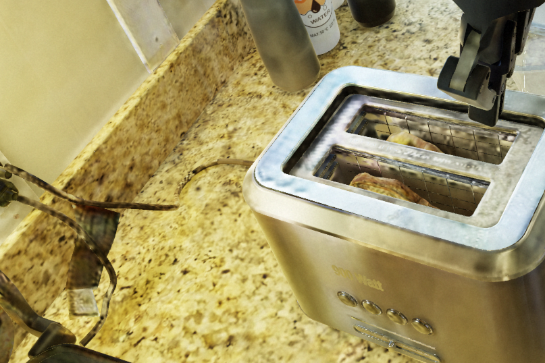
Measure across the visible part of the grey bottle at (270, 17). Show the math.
True span ≈ 7.0 cm
Edge pixels: (248, 27), (297, 7)
Span in the image = √((297 - 248)² + (27 - 7)²) = 53 px
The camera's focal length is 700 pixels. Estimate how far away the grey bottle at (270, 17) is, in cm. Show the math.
Distance = focal length × true span / span in the image = 700 × 7.0 / 53 = 92.5 cm
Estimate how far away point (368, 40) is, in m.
1.048
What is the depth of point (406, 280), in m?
0.522
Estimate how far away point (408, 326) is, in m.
0.574
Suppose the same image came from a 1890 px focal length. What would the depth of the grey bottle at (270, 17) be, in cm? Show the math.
Distance = focal length × true span / span in the image = 1890 × 7.0 / 53 = 249.6 cm
